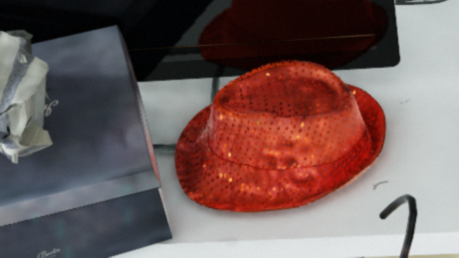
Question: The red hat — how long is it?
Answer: 26 centimeters.

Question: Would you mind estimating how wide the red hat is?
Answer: 17 centimeters.

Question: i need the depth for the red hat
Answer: 170 centimeters.

